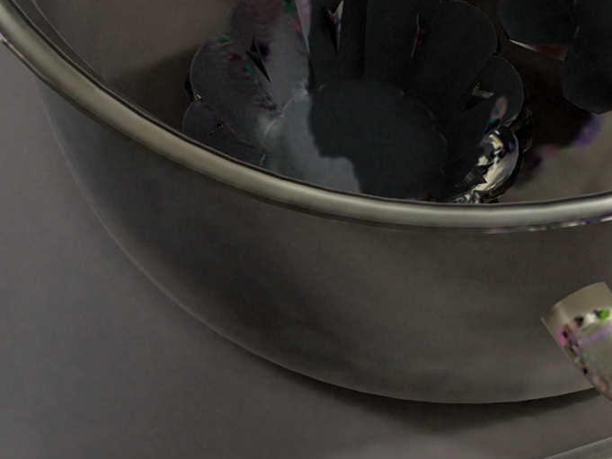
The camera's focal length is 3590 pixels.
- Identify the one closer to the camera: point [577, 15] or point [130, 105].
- point [130, 105]
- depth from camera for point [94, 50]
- ~71.3 centimetres
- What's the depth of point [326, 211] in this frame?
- ~56.7 centimetres
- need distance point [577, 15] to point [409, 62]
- ~3.9 centimetres
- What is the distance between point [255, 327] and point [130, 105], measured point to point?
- ~9.3 centimetres
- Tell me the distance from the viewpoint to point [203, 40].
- ~71.3 centimetres
